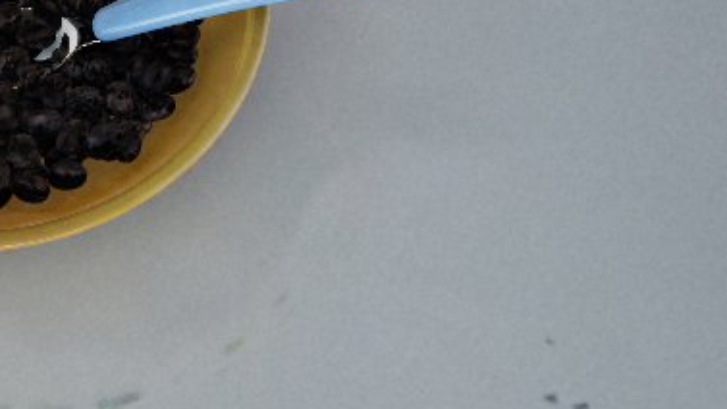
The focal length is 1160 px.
What distance is the spoon near <180, 2> from the camera at? Roughly is fine.
Answer:
The camera is separated from the spoon near <180, 2> by 31 centimeters.
Measure the straight-line distance from pixel <577, 271> to pixel <546, 89>. Roughly is fine.
Answer:
The actual distance between pixel <577, 271> and pixel <546, 89> is close to 6 centimeters.
Pixel <722, 105> and pixel <112, 325>: which is further from the camera?
Answer:
Measured from the camera, the farther of pixel <722, 105> and pixel <112, 325> is pixel <722, 105>.
Estimate how far from the lens pixel <350, 282> is. Roughly is fine.
Answer:
The depth of pixel <350, 282> is 34 centimeters.
Determine the distance from the spoon near <180, 2> to pixel <350, 282>. Roughly is fine.
Answer:
Pixel <350, 282> lies at a distance from the spoon near <180, 2> of about 9 centimeters.
depth from camera for pixel <546, 89>
Roughly is fine.
Answer:
The distance between the lens and pixel <546, 89> is 38 centimeters.
Please report the distance between the lens and pixel <376, 18>. Roughly is fine.
Answer:
Pixel <376, 18> is at a depth of 38 centimeters.
Estimate the camera's range to pixel <577, 271>. Roughly is fine.
Answer:
The camera sees pixel <577, 271> at a depth of 35 centimeters.
